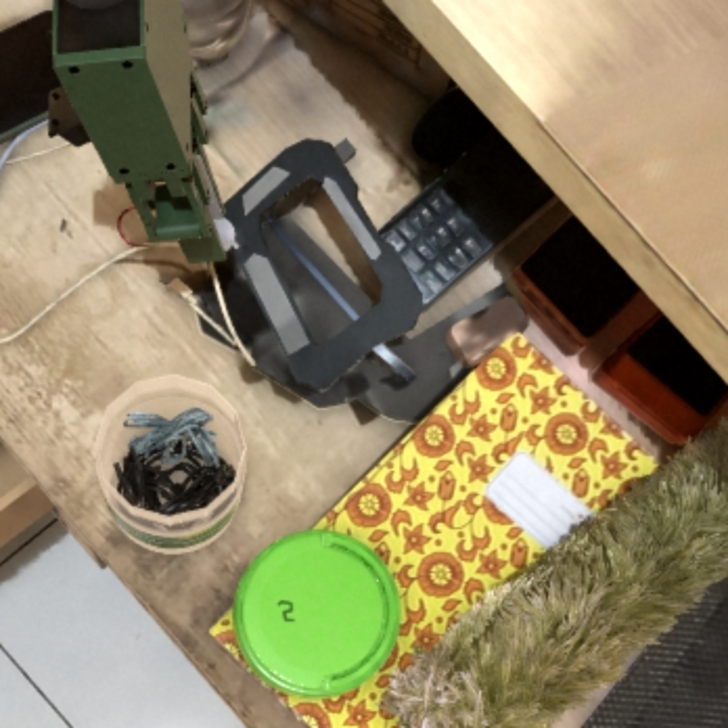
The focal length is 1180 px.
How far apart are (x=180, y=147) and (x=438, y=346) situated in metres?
0.362

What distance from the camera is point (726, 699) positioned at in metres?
0.855

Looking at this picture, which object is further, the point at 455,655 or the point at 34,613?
the point at 34,613

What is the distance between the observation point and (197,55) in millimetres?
927

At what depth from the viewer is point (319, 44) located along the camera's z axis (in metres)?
0.977

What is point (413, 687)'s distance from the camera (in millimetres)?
784

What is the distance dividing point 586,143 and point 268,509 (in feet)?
1.206

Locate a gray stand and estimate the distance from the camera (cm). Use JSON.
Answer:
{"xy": [367, 346], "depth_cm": 81.7}

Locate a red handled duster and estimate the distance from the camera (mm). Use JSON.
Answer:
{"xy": [532, 666], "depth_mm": 745}

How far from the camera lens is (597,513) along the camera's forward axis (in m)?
0.819

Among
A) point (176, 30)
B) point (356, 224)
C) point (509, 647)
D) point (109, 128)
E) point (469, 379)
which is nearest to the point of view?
point (109, 128)

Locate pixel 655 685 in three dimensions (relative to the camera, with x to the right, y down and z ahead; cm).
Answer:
(21.5, 23.6, 85.1)

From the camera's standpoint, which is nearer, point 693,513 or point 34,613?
point 693,513

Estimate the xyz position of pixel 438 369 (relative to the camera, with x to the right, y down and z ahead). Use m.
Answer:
(0.056, 0.004, 0.893)

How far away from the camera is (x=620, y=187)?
62.5cm

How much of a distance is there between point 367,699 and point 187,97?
16.43 inches

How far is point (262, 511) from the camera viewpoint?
0.855 m

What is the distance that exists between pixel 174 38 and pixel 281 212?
325mm

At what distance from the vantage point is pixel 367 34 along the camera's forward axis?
956mm
